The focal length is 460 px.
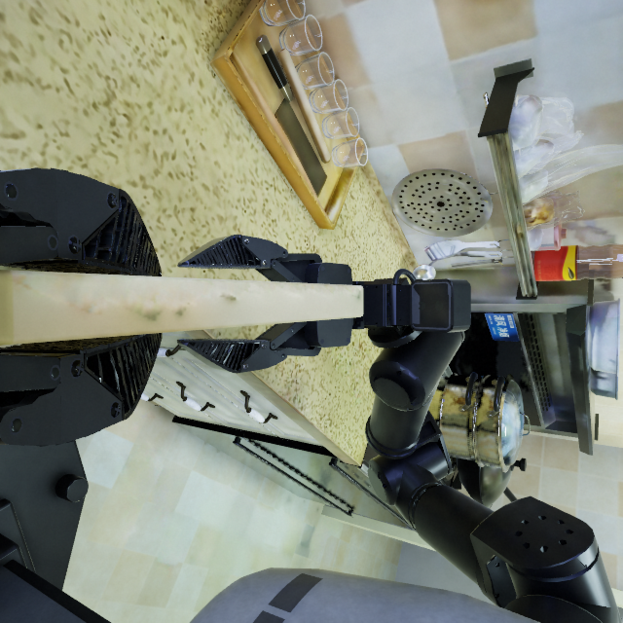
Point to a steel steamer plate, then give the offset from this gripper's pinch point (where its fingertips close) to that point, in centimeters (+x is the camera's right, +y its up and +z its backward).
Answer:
(420, 198), offset (32.9, 26.8, -90.6)

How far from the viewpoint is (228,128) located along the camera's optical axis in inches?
28.55

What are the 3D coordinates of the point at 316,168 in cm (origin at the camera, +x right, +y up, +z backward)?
(1.1, 28.6, -92.4)

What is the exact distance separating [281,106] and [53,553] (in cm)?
106.4

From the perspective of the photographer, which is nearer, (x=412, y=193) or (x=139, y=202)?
(x=139, y=202)

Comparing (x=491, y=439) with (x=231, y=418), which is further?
(x=231, y=418)

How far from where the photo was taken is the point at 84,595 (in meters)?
1.390

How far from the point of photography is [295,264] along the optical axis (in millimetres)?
430

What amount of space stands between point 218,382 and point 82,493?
396 millimetres

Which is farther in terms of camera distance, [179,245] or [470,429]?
[470,429]

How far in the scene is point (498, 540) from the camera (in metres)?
0.468

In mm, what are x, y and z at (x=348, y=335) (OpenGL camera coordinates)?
(35, -23, -448)

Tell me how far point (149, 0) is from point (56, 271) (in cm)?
60.9

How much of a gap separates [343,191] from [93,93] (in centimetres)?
54.4

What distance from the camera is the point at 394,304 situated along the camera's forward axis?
1.469 feet

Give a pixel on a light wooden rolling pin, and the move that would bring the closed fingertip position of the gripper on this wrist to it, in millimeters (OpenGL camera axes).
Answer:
(314, 133), offset (75, 341, -697)

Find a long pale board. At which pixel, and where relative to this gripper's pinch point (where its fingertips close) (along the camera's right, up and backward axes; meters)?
(167,302), offset (0.026, -0.001, 0.063)

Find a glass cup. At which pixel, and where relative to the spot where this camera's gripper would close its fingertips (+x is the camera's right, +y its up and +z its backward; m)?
[299, 32], offset (0.048, 0.473, -0.590)

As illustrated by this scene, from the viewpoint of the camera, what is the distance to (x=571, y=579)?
16.15 inches

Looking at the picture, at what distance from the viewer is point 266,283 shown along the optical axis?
17.4 centimetres

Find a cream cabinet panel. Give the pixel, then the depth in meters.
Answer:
(189,385), 1.117 meters

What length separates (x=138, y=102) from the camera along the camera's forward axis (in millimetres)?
589
